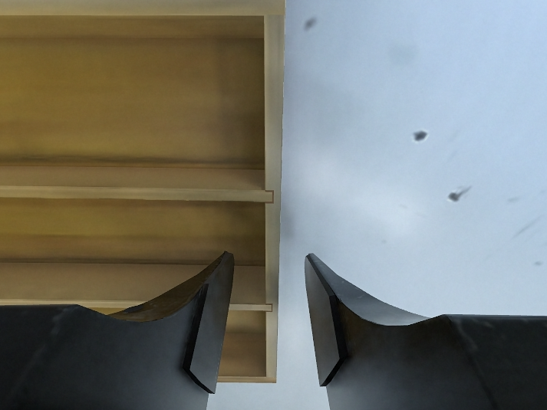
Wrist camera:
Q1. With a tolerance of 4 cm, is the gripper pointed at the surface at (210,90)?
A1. No.

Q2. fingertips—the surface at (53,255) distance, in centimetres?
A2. 14.8 cm.

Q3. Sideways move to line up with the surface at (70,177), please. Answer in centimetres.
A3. 9.7 cm left.

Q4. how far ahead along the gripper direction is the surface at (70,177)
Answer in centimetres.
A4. 1.5 cm.

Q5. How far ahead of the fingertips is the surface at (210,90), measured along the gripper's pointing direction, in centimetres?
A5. 4.8 cm.

